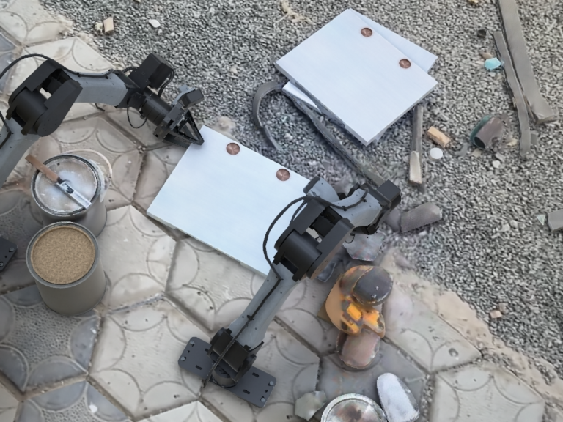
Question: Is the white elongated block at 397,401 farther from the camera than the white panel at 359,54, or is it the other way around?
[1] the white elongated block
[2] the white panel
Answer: [2]

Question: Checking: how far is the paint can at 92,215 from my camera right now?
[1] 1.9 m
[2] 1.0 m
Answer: [1]

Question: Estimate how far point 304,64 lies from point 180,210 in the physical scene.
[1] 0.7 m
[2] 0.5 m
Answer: [2]

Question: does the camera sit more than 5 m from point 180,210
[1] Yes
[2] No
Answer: [2]

